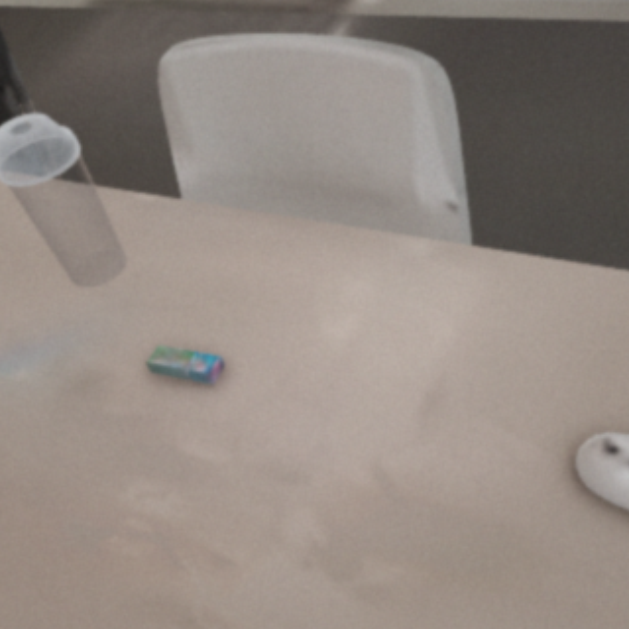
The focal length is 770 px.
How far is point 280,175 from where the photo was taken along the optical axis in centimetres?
118.4

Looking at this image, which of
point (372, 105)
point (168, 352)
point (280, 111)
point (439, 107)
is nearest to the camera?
point (168, 352)

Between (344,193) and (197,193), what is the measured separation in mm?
250

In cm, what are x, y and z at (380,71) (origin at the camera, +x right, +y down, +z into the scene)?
(8.6, -31.5, 99.3)

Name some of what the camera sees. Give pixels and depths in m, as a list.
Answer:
- tall clear drink bottle (89, 225): 0.938 m

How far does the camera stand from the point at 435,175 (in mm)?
1034

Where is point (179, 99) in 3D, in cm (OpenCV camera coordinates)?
(-19.4, -31.5, 114.9)

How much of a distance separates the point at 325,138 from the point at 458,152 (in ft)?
0.680

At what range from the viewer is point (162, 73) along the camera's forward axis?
1128mm

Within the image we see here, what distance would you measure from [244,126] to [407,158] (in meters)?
0.260

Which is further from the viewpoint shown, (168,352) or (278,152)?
(278,152)

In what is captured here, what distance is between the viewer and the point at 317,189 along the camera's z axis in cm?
117.2

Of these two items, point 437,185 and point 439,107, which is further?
point 437,185

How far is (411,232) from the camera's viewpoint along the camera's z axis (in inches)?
44.28

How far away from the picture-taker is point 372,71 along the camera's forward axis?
3.282 ft

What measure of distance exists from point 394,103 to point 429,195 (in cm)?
13.7

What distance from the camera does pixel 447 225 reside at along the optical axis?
1071 millimetres

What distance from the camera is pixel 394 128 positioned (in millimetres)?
1033
